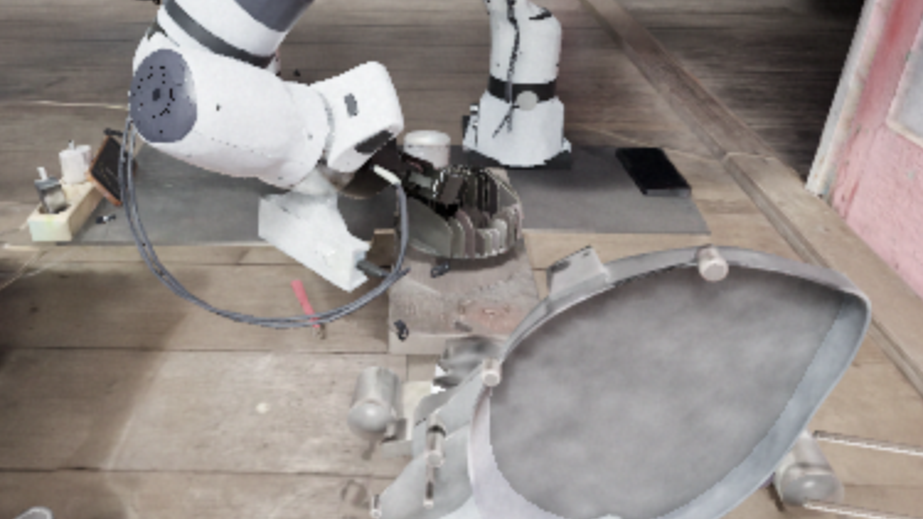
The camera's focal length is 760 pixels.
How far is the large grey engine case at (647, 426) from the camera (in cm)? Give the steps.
True size ≈ 34.4 cm
Endpoints: (371, 512), (851, 363)
Apparent size = √((851 - 371)² + (512 - 363)²) = 503 px
Distance from the camera = focal length × true size / apparent size = 760 × 34.4 / 503 = 52.0 cm
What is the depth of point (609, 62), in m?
1.825
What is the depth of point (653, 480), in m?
0.537
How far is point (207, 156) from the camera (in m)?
0.553
